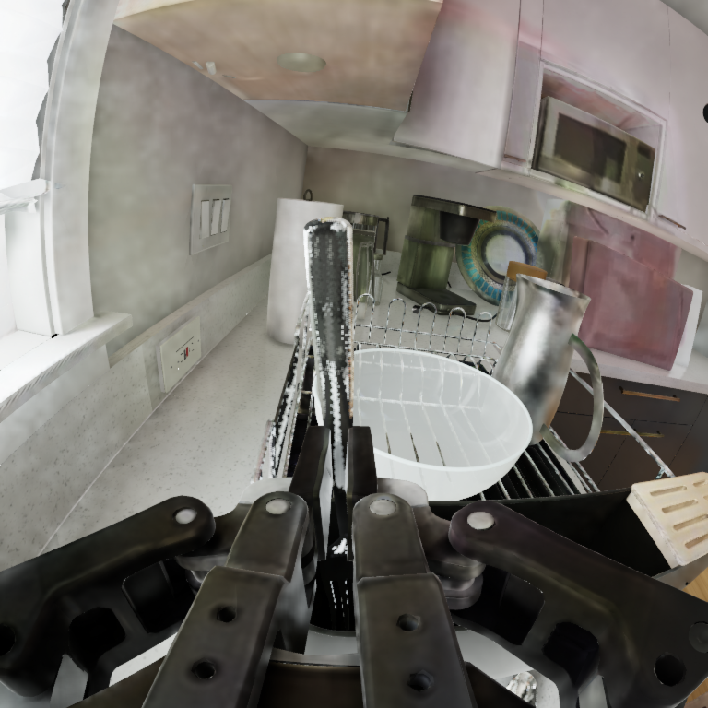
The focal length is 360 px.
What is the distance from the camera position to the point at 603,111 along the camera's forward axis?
0.969 metres

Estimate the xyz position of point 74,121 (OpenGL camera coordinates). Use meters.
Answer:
(-0.251, 0.209, -0.209)

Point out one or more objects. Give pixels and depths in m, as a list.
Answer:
- metal drinkware container (542, 313): 0.307 m
- dusty pink box (630, 312): 0.933 m
- coffee maker (436, 244): 1.131 m

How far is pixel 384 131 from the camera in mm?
799

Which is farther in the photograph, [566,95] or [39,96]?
[566,95]

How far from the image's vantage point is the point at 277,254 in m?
0.663

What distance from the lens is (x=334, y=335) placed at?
0.096 m

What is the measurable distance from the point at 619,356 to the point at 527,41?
1.095 m

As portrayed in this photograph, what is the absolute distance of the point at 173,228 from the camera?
18.73 inches

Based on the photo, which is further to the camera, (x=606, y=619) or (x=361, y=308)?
(x=361, y=308)

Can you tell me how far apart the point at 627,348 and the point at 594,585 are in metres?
1.287

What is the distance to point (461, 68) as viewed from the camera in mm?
815

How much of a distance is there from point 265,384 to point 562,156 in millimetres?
1146

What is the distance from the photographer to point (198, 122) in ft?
1.487

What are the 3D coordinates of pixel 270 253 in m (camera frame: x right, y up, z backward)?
(-0.255, 0.308, -1.062)

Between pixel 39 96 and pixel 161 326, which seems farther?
pixel 161 326

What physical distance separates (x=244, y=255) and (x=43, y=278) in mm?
612

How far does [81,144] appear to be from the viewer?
23.1 cm
